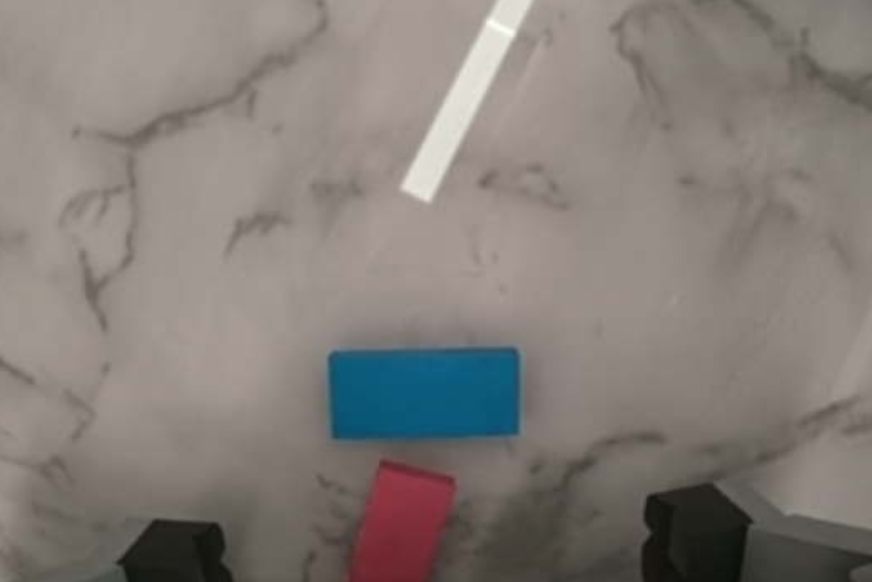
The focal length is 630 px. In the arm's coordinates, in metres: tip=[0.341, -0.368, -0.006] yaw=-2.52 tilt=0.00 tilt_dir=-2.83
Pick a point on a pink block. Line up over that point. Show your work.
Pink block: at (400, 546)
Where the gripper would land: (428, 437)
Gap right in the picture ≈ -0.009 m
Gap up in the picture ≈ -0.029 m
Picture right, in the arm's axes = (cos(yaw), sin(yaw)) = (cos(-2.52), sin(-2.52)) = (-0.813, -0.582)
Picture up, in the arm's axes = (-sin(yaw), cos(yaw)) = (0.582, -0.813)
Move = gap right × picture right + gap up × picture up = -0.009 × (-0.813, -0.582) + (-0.029) × (0.582, -0.813) = (-0.010, 0.029) m
Goal = tip + move = (0.341, -0.368) + (-0.010, 0.029) = (0.331, -0.339) m
Length of the move = √((-0.010)² + 0.029²) = 0.031 m
Lined up before the move (within 0.02 m)? 0.031 ≥ 0.02, so no
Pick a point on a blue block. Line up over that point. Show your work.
Blue block: at (430, 397)
Where the gripper would land: (428, 437)
Gap right in the picture ≈ 0.001 m
Gap up in the picture ≈ 0.009 m
Picture right, in the arm's axes = (cos(yaw), sin(yaw)) = (cos(-2.52), sin(-2.52)) = (-0.813, -0.582)
Picture up, in the arm's axes = (-sin(yaw), cos(yaw)) = (0.582, -0.813)
Move = gap right × picture right + gap up × picture up = 0.001 × (-0.813, -0.582) + 0.009 × (0.582, -0.813) = (0.004, -0.008) m
Goal = tip + move = (0.341, -0.368) + (0.004, -0.008) = (0.345, -0.376) m
Length of the move = √(0.004² + (-0.008)²) = 0.009 m
Lined up before the move (within 0.02 m)? 0.009 < 0.02, so yes
